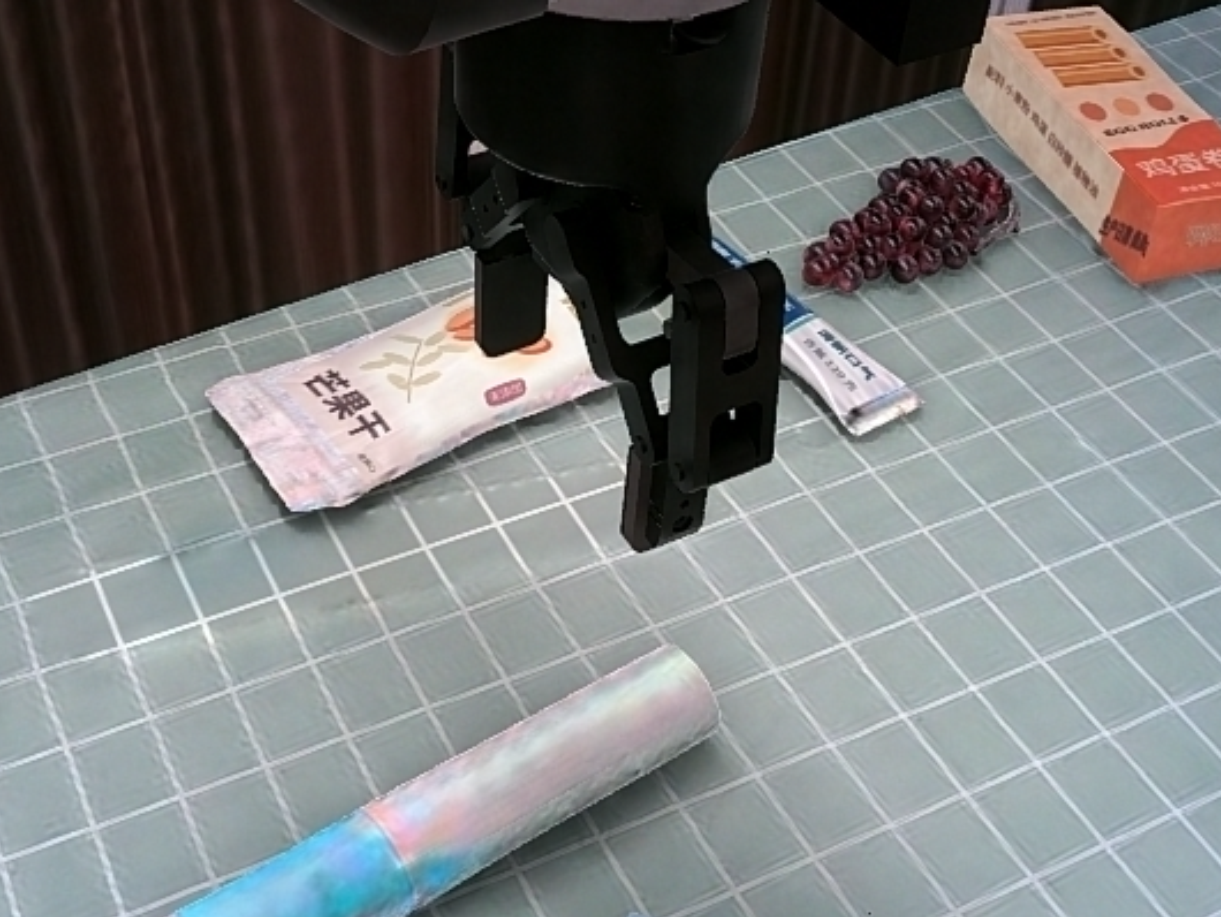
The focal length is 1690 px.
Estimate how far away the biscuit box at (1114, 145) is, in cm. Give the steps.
Actual size: about 10.1 cm
Edge pixels: (1060, 200), (1175, 85)
Apparent size = sqrt((1175 - 1060)^2 + (200 - 85)^2) = 163 px
Depth = focal length * actual size / apparent size = 1690 * 10.1 / 163 = 104.7 cm
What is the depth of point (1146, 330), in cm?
96.1
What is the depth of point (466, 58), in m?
0.396
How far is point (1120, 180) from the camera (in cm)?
98.3
